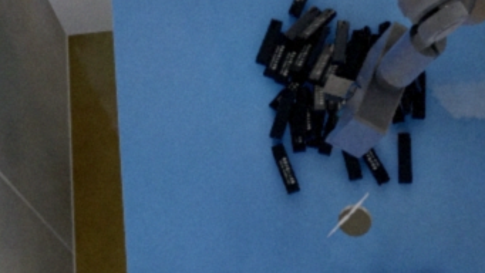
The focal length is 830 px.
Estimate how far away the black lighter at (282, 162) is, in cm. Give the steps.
True size ≈ 8.0 cm
Edge pixels: (276, 145), (294, 193)
Size in the image = sqrt((294 - 276)^2 + (193 - 145)^2) = 51 px
Distance from the camera = focal length * true size / size in the image = 830 * 8.0 / 51 = 130.2 cm
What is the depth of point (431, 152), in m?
1.240
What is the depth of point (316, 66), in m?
1.263
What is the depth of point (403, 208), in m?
1.216
